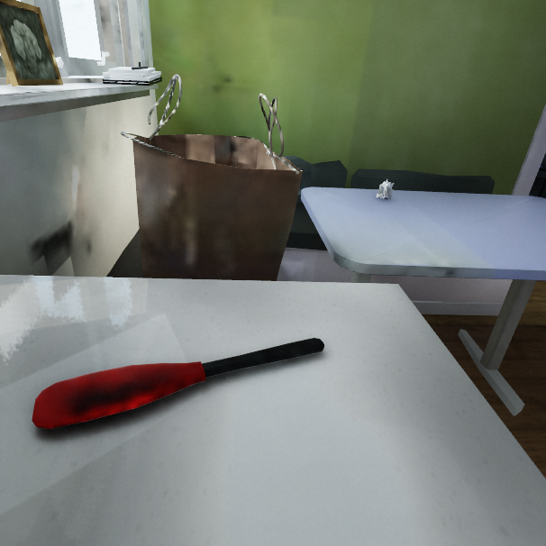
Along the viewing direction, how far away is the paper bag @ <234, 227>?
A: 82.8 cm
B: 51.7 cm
B
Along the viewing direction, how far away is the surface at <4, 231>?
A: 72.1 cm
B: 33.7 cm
A
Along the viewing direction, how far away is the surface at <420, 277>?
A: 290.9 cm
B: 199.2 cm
B
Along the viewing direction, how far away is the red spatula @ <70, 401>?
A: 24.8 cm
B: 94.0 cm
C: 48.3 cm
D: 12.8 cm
A
